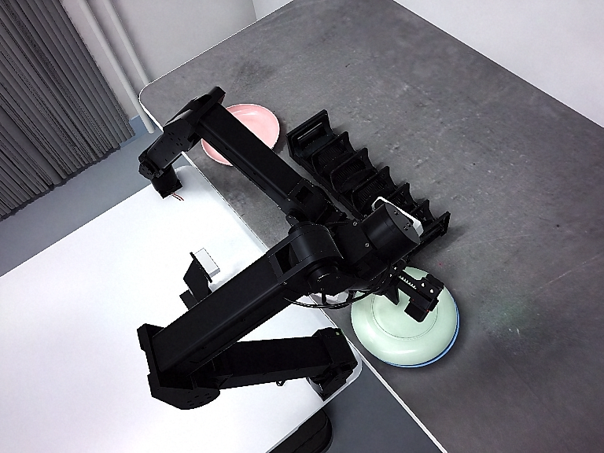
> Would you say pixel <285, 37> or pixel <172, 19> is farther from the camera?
pixel <172, 19>
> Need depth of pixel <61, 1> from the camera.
around 1.80 m
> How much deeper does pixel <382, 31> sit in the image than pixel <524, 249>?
around 0.40 m
